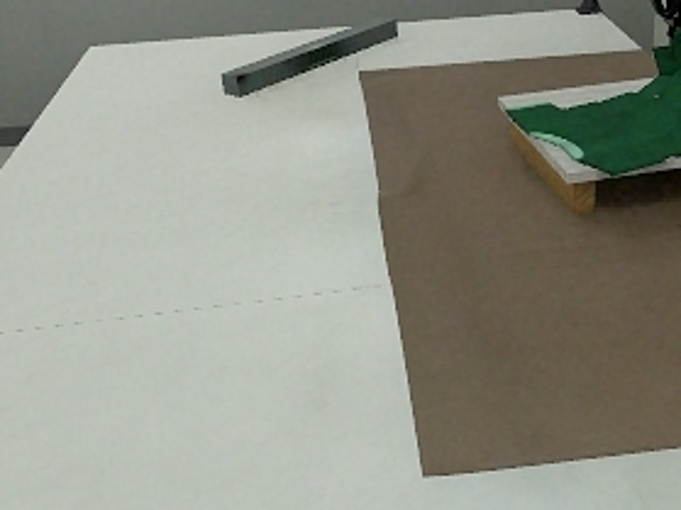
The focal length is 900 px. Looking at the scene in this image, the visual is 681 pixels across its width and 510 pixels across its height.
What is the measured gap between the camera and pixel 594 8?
275.8cm

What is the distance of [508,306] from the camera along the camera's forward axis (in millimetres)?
1351

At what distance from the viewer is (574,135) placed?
1.668 m

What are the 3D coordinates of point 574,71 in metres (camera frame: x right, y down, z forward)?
(0.609, -0.469, 2.288)

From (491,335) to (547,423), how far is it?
211 mm

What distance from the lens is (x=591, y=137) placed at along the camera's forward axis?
1.649m

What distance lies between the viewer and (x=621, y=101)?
1.789 meters

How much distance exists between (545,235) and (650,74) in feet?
2.994

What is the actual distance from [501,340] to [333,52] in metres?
1.443

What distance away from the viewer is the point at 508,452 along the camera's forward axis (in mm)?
1065

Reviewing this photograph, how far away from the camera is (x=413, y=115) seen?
2.107 meters

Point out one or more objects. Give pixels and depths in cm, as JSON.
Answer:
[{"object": "bar", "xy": [355, 37], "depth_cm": 257.3}]

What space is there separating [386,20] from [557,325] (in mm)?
1597

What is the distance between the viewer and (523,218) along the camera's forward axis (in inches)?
63.01

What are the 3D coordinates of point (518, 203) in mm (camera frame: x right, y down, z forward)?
(336, -95, 1654)
